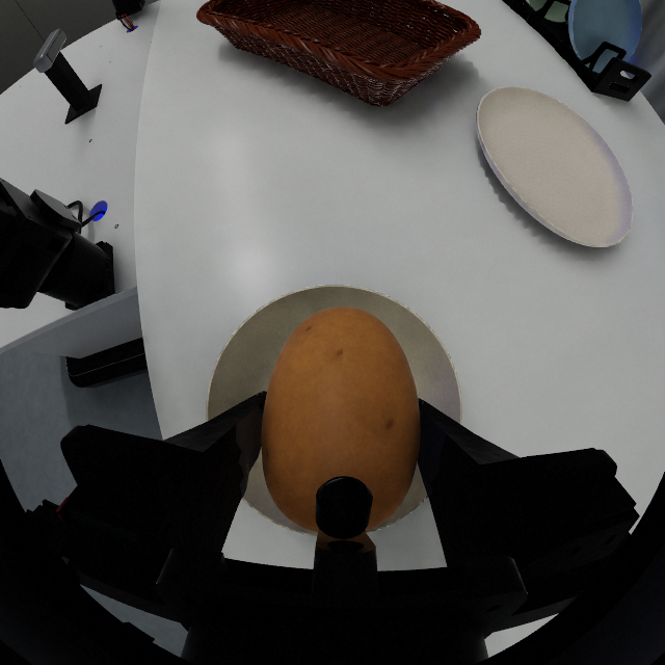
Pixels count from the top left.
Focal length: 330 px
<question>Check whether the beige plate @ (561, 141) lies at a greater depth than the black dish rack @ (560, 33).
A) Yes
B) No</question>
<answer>B) No</answer>
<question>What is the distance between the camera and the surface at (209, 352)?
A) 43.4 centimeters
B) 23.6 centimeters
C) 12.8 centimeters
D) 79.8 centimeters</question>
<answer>B) 23.6 centimeters</answer>
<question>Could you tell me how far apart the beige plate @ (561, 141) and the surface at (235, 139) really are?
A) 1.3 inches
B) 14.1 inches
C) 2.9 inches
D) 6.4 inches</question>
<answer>B) 14.1 inches</answer>
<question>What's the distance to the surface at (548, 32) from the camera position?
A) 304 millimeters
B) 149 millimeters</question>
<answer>A) 304 millimeters</answer>
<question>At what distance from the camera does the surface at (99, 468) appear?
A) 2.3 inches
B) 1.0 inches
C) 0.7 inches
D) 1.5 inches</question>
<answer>A) 2.3 inches</answer>
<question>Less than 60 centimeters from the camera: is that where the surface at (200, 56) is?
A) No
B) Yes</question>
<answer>B) Yes</answer>
